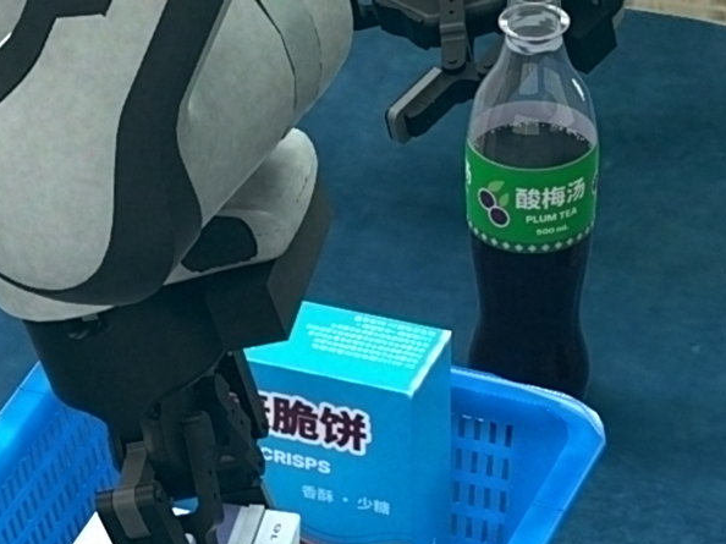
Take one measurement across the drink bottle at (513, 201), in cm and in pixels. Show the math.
Actual size ≈ 6.2 cm
Edge pixels: (467, 201), (596, 201)
Size in pixels = 596 − 467 = 129 px
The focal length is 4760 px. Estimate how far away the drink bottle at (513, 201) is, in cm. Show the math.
Distance from the camera = focal length × actual size / size in pixels = 4760 × 6.2 / 129 = 228.8 cm
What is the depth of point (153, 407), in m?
1.814
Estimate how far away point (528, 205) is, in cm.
225.4
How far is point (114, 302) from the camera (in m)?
1.663
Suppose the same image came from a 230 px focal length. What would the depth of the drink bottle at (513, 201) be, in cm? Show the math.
Distance from the camera = focal length × actual size / size in pixels = 230 × 6.2 / 129 = 11.1 cm
